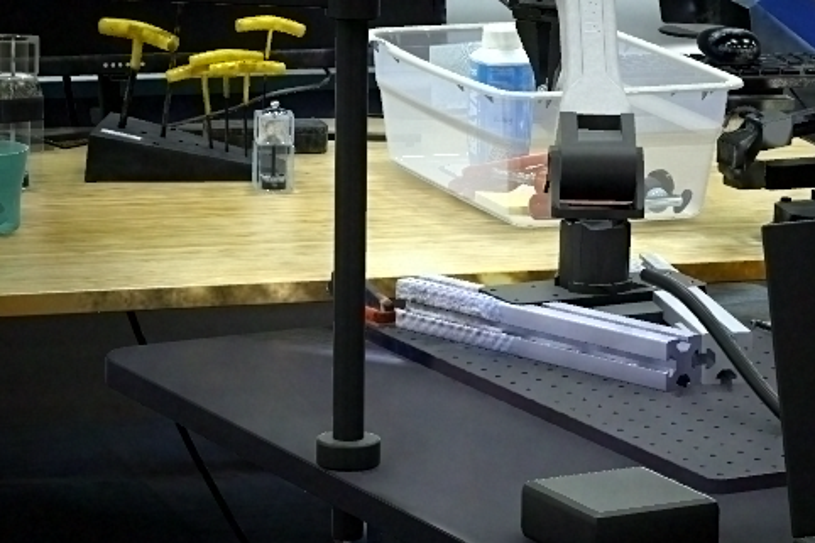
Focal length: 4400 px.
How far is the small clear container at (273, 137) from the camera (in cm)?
440.0
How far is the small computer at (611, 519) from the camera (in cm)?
333.3
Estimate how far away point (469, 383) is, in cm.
375.2
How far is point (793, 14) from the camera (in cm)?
517.9
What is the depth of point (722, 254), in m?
4.214
